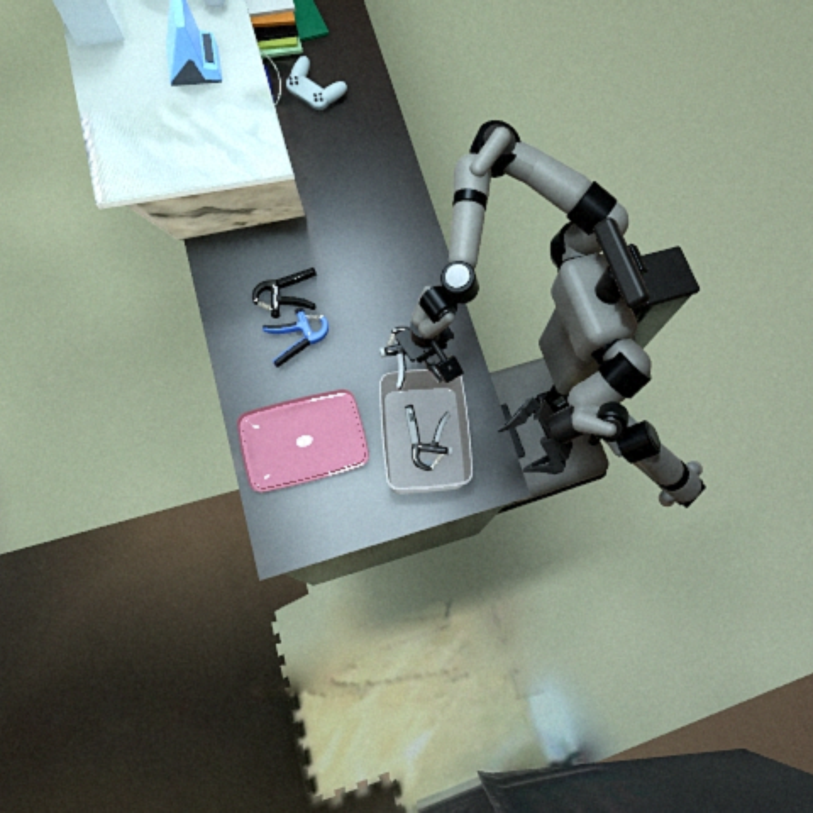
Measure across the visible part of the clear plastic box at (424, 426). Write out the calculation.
True span ≈ 27.8 cm
Edges: (420, 369), (430, 492)
Apparent span = √((430 − 420)² + (492 − 369)²) = 123 px
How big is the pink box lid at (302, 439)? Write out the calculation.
True span ≈ 26.6 cm
Edges: (242, 455), (362, 425)
Apparent span = √((362 − 242)² + (455 − 425)²) = 124 px
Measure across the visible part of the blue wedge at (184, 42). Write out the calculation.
True span ≈ 9.4 cm
Edges: (166, 44), (214, 39)
Apparent span = √((214 − 166)² + (44 − 39)²) = 48 px
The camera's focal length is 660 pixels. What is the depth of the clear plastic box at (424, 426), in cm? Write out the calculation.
Distance from the camera = focal length × true span / apparent span = 660 × 27.8 / 123 = 149.2 cm
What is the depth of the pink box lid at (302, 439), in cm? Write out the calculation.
Distance from the camera = focal length × true span / apparent span = 660 × 26.6 / 124 = 141.6 cm
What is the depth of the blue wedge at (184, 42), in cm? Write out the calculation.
Distance from the camera = focal length × true span / apparent span = 660 × 9.4 / 48 = 129.2 cm
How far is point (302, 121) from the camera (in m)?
1.726
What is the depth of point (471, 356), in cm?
158.8
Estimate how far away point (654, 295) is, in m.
1.337
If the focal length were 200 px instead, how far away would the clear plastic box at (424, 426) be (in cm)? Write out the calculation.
Distance from the camera = focal length × true span / apparent span = 200 × 27.8 / 123 = 45.2 cm
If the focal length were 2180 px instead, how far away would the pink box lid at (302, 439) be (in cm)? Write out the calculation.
Distance from the camera = focal length × true span / apparent span = 2180 × 26.6 / 124 = 467.6 cm
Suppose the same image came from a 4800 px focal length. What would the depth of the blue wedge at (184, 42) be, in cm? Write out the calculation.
Distance from the camera = focal length × true span / apparent span = 4800 × 9.4 / 48 = 940.0 cm
